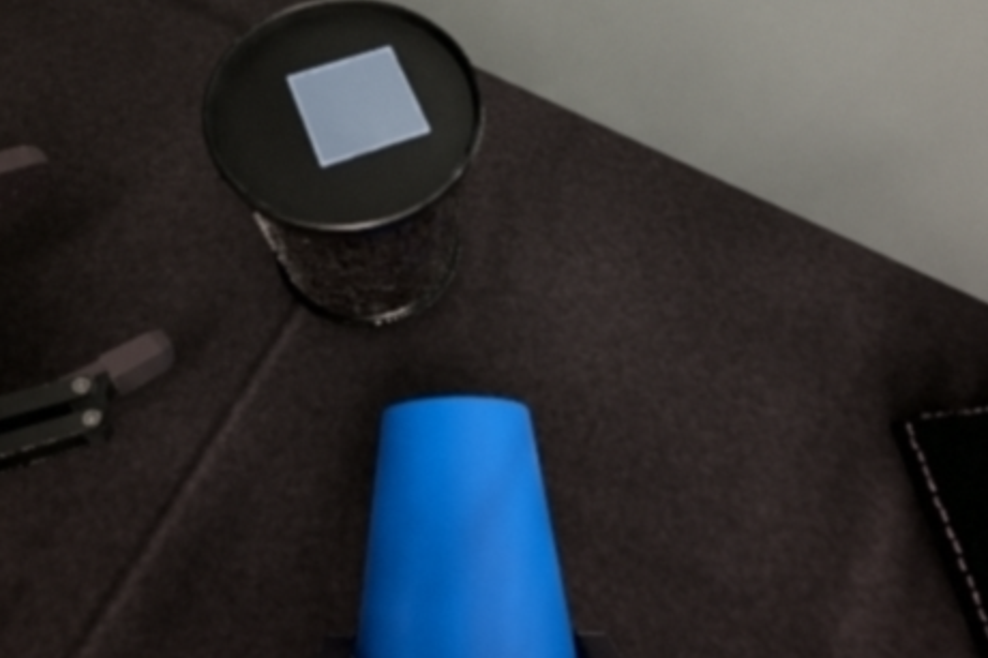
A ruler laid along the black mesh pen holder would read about 12.7 cm.
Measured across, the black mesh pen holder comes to 8.0 cm.
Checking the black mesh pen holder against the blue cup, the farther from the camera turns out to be the black mesh pen holder.
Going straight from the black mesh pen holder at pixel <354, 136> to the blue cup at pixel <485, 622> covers 13.2 cm.
